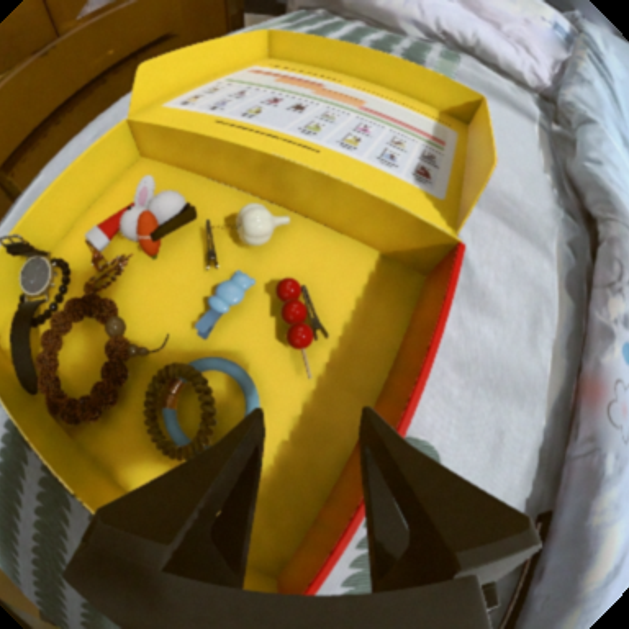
> Which lies nearer to the arm's fingertips, the black strap wristwatch or the garlic hair clip located at column 256, row 217? Answer in JSON.
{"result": "garlic hair clip"}
> Is the red candied fruit hair clip located at column 292, row 294 or the brown beaded bracelet located at column 79, row 408 nearer my end effector? Answer in JSON.
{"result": "red candied fruit hair clip"}
> how far till the fingertips are even with the light blue bangle located at column 213, row 364
(in cm) Answer in JSON.
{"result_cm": 6.7}
